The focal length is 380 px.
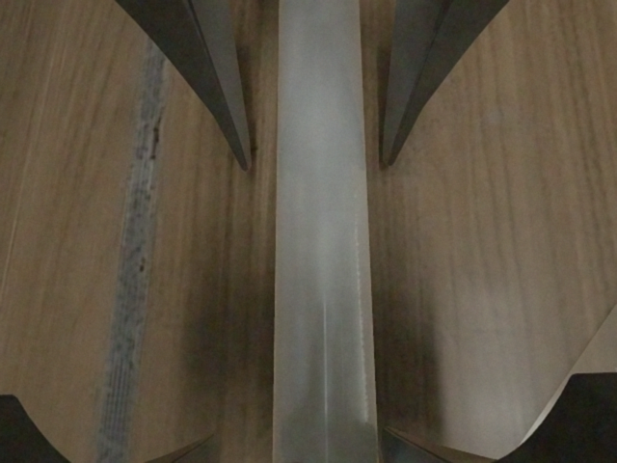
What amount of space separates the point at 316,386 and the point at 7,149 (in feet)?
0.874

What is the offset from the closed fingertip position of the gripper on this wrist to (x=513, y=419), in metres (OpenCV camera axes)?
(0.087, -0.004, 0.009)

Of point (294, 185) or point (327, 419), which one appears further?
point (294, 185)

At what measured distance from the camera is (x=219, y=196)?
210 millimetres

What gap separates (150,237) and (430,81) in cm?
16.6

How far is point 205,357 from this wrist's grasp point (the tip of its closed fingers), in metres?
0.069

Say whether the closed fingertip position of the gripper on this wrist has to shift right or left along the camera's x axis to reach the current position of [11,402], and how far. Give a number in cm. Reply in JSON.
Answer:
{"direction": "left", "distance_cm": 3.4}

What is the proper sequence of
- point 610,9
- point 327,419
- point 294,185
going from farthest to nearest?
1. point 610,9
2. point 294,185
3. point 327,419

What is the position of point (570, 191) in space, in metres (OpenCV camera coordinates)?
(0.117, -0.018, 0.169)

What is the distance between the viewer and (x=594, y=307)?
15.7cm

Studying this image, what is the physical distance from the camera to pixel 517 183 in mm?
175

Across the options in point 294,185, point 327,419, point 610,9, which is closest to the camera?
point 327,419

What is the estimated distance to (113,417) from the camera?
196 millimetres

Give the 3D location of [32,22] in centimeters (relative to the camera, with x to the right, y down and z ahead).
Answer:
(-20.5, -15.5, 28.0)

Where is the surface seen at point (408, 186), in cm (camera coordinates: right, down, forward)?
(4.9, -2.2, 18.6)

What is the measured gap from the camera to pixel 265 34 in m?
0.227

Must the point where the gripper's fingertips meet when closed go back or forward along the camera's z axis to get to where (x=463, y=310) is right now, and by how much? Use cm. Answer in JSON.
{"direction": "forward", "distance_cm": 2.2}

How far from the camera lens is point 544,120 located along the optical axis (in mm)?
178

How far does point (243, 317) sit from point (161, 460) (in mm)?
93

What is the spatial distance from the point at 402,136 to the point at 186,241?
0.127 m

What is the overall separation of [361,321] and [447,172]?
88 millimetres

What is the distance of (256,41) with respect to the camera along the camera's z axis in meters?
0.227

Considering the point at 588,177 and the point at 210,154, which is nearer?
the point at 588,177

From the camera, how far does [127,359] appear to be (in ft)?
0.660

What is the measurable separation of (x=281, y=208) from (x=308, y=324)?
50 millimetres

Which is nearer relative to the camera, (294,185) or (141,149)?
(294,185)

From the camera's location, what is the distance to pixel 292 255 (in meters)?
0.150
